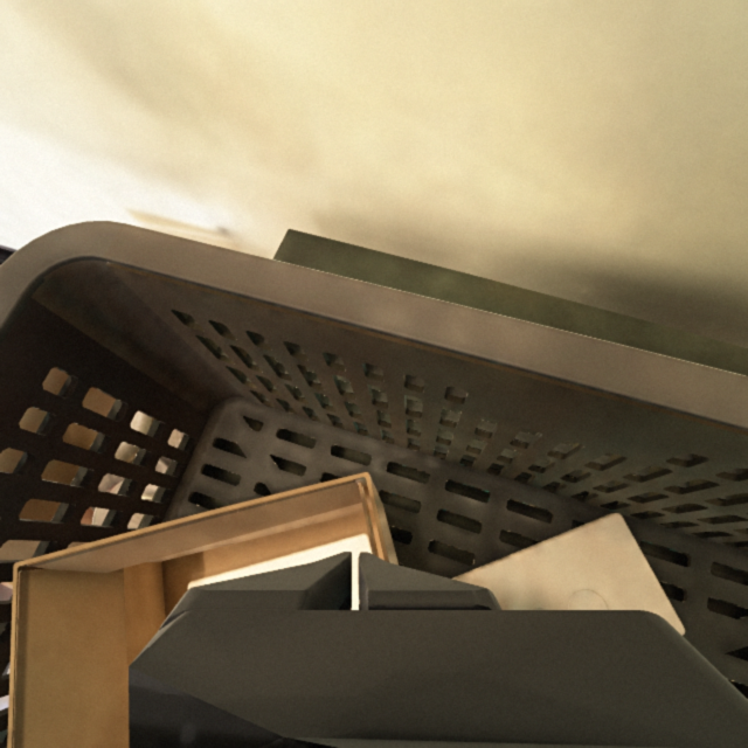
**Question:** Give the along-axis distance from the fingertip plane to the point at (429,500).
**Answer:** 170 mm

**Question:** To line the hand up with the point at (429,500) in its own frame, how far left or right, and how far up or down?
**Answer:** right by 43 mm / down by 39 mm

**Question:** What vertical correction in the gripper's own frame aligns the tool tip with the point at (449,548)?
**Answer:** down by 80 mm

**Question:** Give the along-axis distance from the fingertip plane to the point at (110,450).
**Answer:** 114 mm

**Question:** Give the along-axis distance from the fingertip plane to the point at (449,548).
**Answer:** 186 mm

